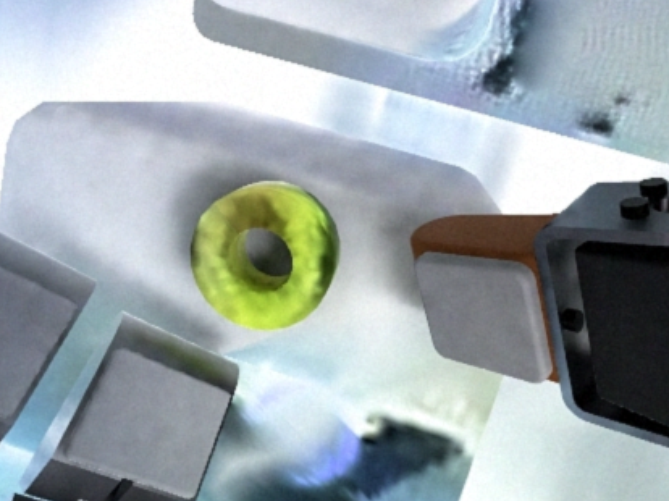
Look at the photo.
The camera is separated from the yellow-green tape roll near (262, 306) by twelve centimetres.
Point (584, 390) appears at a camera distance of ten centimetres.
The photo places point (126, 487) at a depth of eleven centimetres.
From point (83, 484) to the yellow-green tape roll near (262, 306) it is five centimetres.
